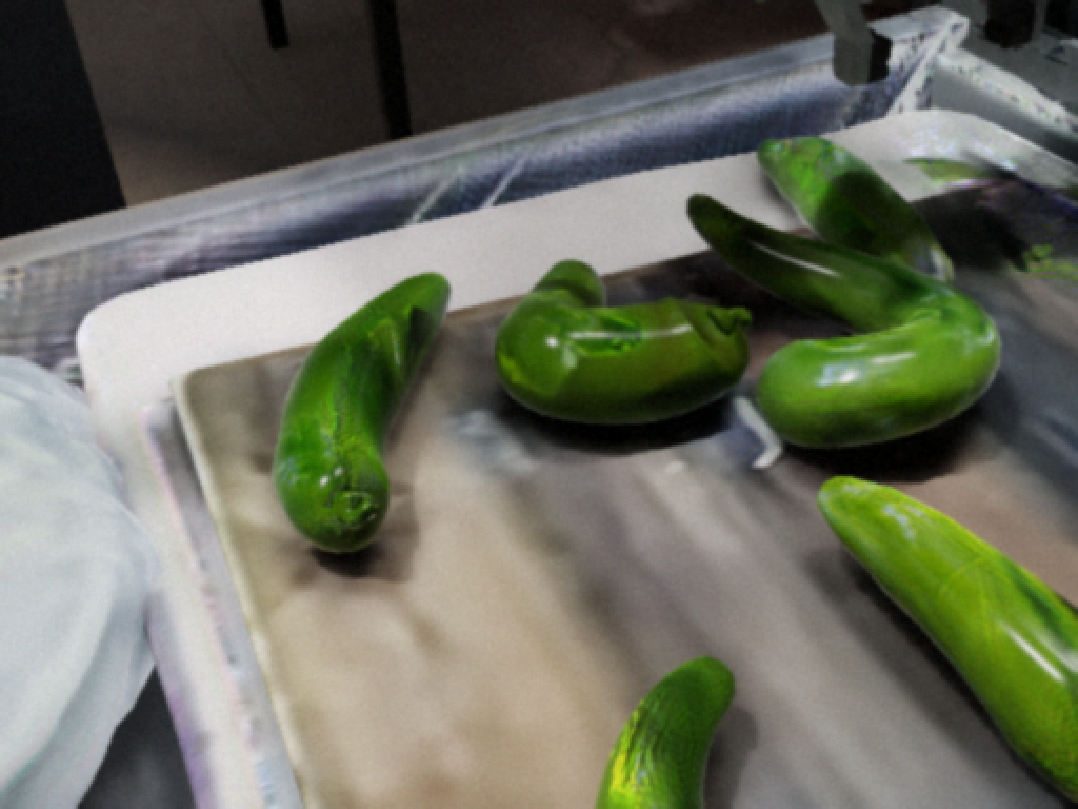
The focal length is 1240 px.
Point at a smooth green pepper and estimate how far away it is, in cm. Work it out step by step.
Location: (679, 715)
Edge pixels: (625, 724), (709, 749)
Size in pixels = √((709 - 625)² + (749 - 724)²) = 88 px
Actual size ≈ 2.2 cm
Distance = focal length · actual size / size in pixels = 1240 · 2.2 / 88 = 31.0 cm
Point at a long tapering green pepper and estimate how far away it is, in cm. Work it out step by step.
Location: (950, 601)
Edge pixels: (941, 650), (1032, 573)
Size in pixels = √((1032 - 941)² + (650 - 573)²) = 119 px
Actual size ≈ 3.1 cm
Distance = focal length · actual size / size in pixels = 1240 · 3.1 / 119 = 32.3 cm
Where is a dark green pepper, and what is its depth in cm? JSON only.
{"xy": [329, 504], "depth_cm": 36.7}
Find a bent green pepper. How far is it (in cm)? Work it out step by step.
Location: (662, 378)
Edge pixels: (503, 321), (734, 387)
Size in pixels = √((734 - 503)² + (387 - 321)²) = 240 px
Actual size ≈ 8.4 cm
Distance = focal length · actual size / size in pixels = 1240 · 8.4 / 240 = 43.4 cm
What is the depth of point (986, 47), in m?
0.696
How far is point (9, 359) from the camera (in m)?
0.500
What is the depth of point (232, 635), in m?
0.375
